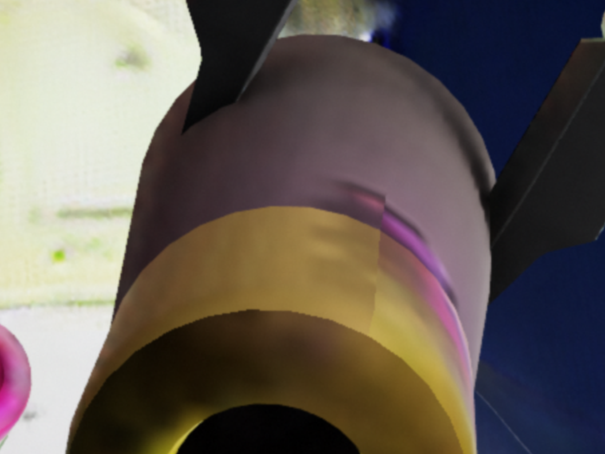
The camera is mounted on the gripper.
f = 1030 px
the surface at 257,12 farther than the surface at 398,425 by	0.065 meters
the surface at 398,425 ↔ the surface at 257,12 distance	0.079 meters
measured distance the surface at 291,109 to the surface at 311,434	0.041 meters
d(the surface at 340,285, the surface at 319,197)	0.023 meters
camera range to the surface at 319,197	0.101 meters
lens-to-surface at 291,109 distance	0.131 meters
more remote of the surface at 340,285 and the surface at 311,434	The surface at 311,434
